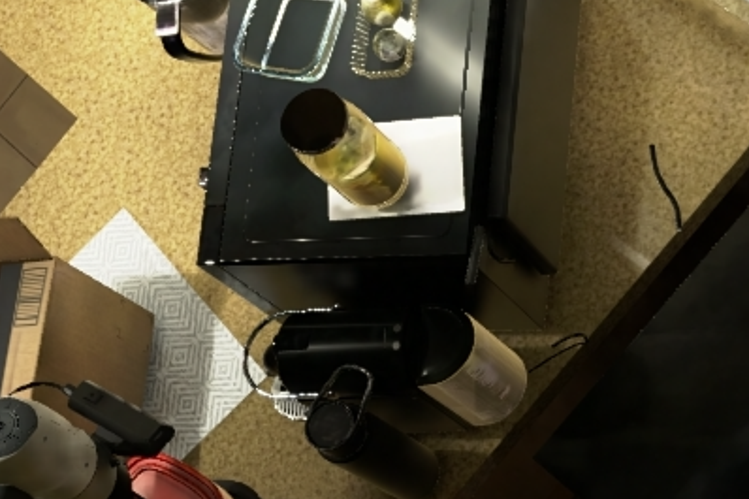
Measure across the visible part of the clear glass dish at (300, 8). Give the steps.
Actual span: about 11.4 cm
Opposite edges: (248, 7), (336, 36)
Span in the image = sqrt((336 - 248)^2 + (36 - 7)^2) = 93 px
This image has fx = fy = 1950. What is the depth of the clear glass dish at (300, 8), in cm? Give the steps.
Distance = focal length * actual span / span in the image = 1950 * 11.4 / 93 = 239.0 cm
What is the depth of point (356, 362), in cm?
226.7
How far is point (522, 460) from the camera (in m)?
3.041
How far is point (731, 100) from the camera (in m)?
2.416
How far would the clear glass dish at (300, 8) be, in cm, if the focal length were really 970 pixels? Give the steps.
Distance = focal length * actual span / span in the image = 970 * 11.4 / 93 = 118.9 cm
